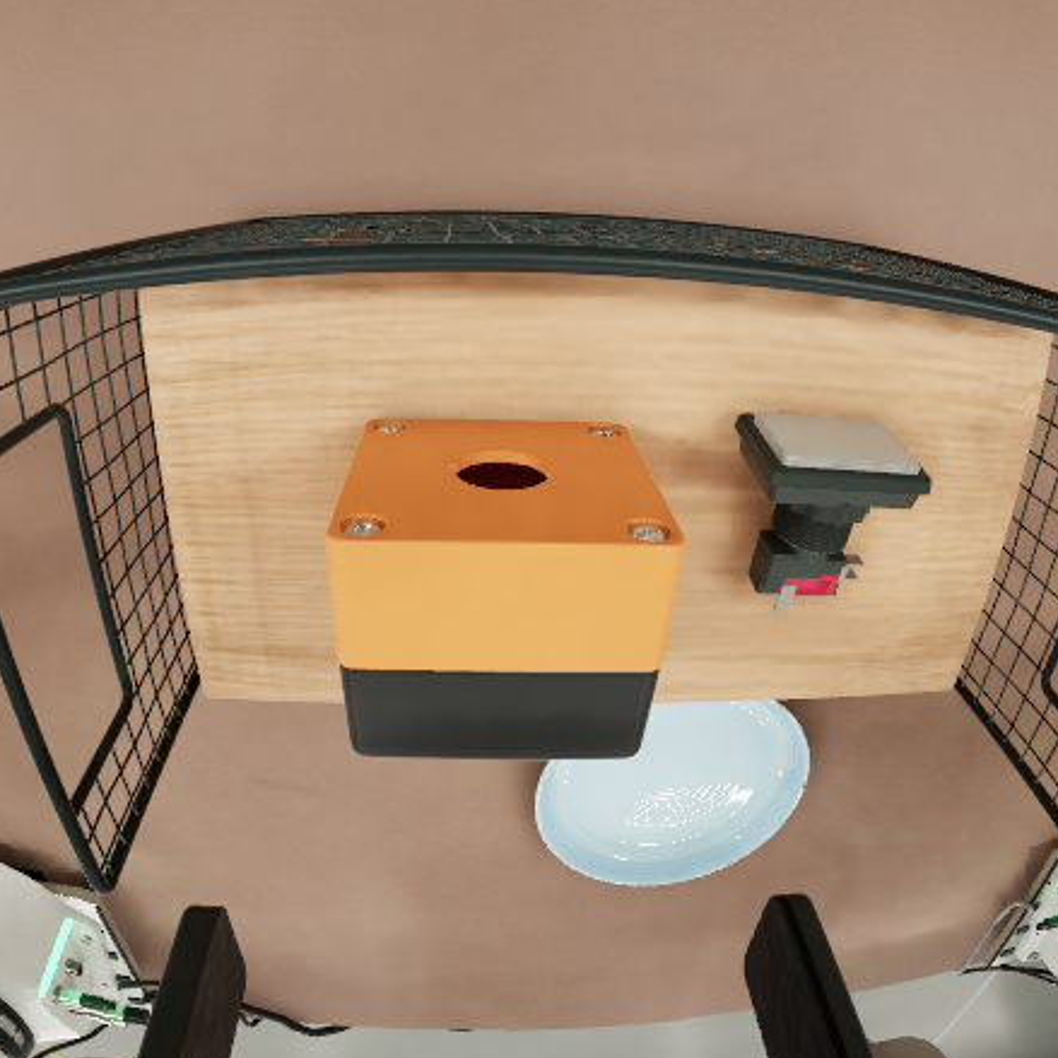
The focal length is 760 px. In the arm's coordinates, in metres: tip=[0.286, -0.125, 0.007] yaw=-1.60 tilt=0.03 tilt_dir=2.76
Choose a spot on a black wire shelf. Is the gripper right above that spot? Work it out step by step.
Black wire shelf: pixel (273, 300)
Where the gripper would land: (491, 703)
Gap right in the picture ≈ -0.058 m
Gap up in the picture ≈ 0.079 m
Picture right, in the arm's axes = (cos(yaw), sin(yaw)) = (cos(-1.60), sin(-1.60)) = (-0.029, -1.000)
Picture up, in the arm's axes = (-sin(yaw), cos(yaw)) = (1.000, -0.029)
Move = gap right · picture right + gap up · picture up = -0.058 · (-0.029, -1.000) + 0.079 · (1.000, -0.029) = (0.081, 0.056) m
New position = tip + move = (0.286, -0.125) + (0.081, 0.056) = (0.367, -0.069) m
Length of the move = √(0.081² + 0.056²) = 0.098 m
Lined up (within 0.02 m)? 0.098 ≥ 0.02, so no
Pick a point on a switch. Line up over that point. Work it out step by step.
Switch: pixel (810, 512)
Where the gripper would land: (491, 703)
Gap right in the picture ≈ 0.089 m
Gap up in the picture ≈ 0.029 m
Picture right, in the arm's axes = (cos(yaw), sin(yaw)) = (cos(-1.60), sin(-1.60)) = (-0.029, -1.000)
Picture up, in the arm's axes = (-sin(yaw), cos(yaw)) = (1.000, -0.029)
Move = gap right · picture right + gap up · picture up = 0.089 · (-0.029, -1.000) + 0.029 · (1.000, -0.029) = (0.026, -0.090) m
New position = tip + move = (0.286, -0.125) + (0.026, -0.090) = (0.312, -0.215) m
Length of the move = √(0.026² + (-0.090)²) = 0.094 m
Lined up already (within 0.02 m)? 0.094 ≥ 0.02, so no
